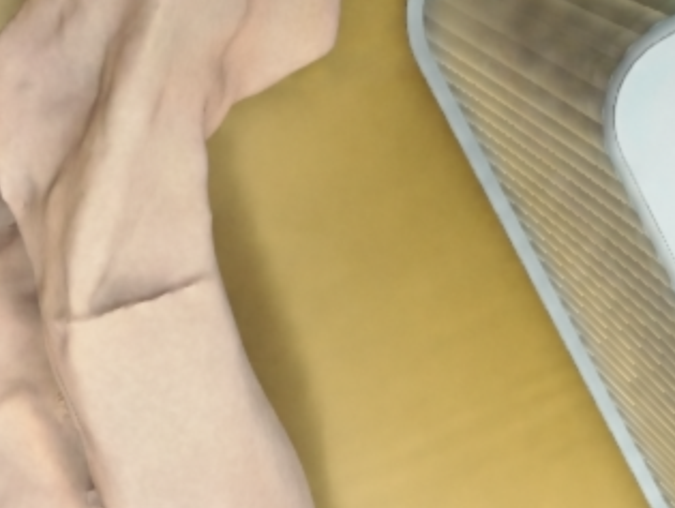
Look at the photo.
**Question:** How far does the camera sit from the surface at (626, 504)?
**Answer:** Around 49.1cm

**Question:** The surface at (448, 438) nearer to the lens than the surface at (5, 114)? Write 1 for yes and 0 for no.
**Answer:** 0

**Question:** distance camera the surface at (577, 331)
**Answer:** Around 46.8cm

**Question:** Find the depth of the surface at (339, 309).
**Answer:** Around 46.6cm

